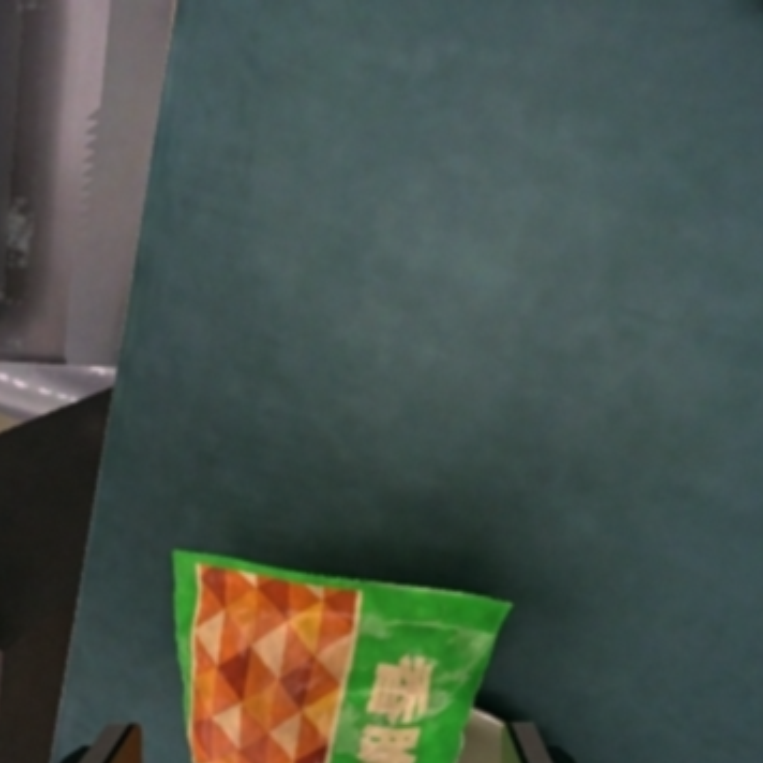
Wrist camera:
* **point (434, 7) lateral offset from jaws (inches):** right by 1.1
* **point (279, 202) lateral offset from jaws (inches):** left by 0.6
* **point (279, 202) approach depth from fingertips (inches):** 1.9
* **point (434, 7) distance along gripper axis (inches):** 0.9
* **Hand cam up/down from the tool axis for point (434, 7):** up
